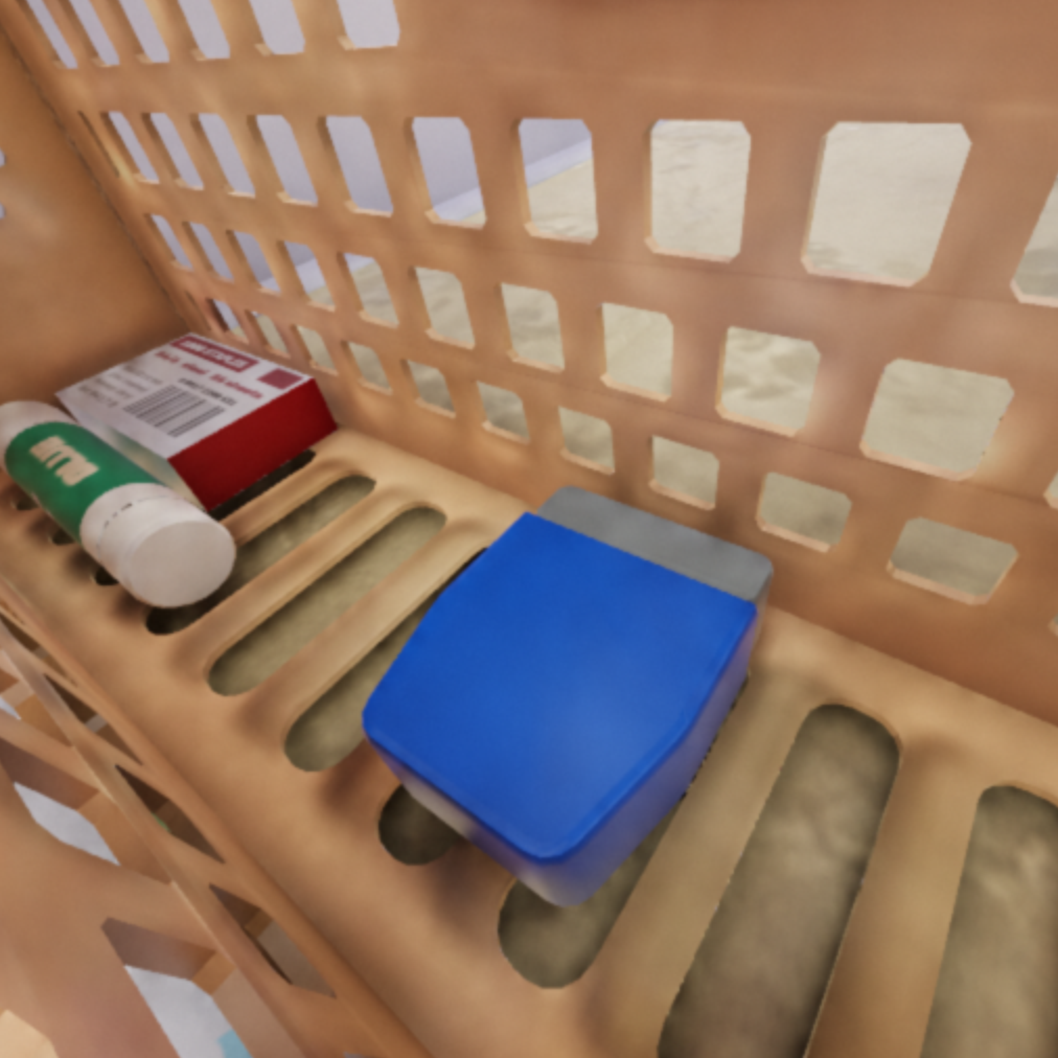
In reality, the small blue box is 4.3cm wide.
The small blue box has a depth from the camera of 7.4cm.
